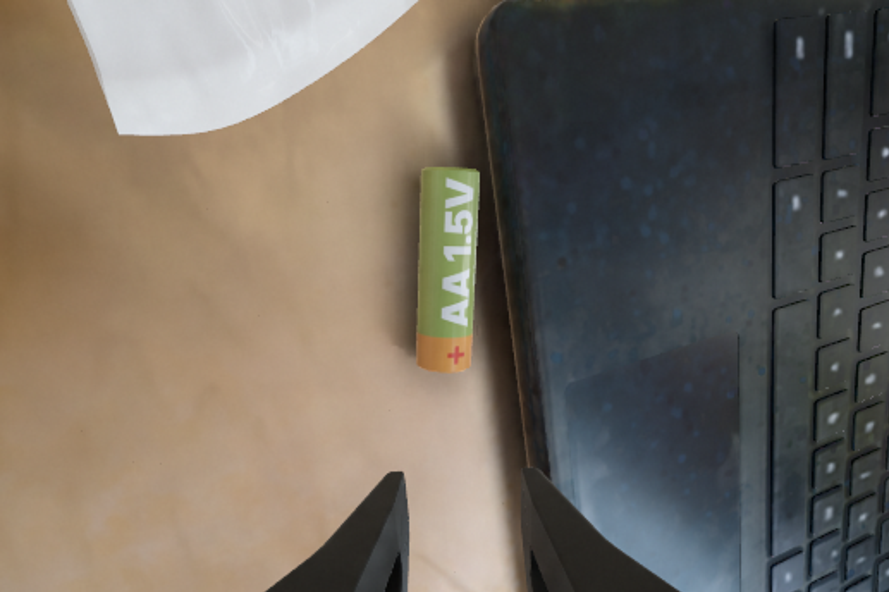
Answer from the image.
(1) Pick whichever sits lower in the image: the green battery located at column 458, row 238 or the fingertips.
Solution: the fingertips
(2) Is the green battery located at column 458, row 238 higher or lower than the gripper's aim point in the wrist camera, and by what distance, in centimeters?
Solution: up by 3.5
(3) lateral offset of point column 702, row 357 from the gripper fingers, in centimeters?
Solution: right by 7.4
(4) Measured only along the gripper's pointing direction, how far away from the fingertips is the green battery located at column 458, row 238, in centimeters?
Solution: 5.1
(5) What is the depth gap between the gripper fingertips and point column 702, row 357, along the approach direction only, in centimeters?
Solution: 7.2
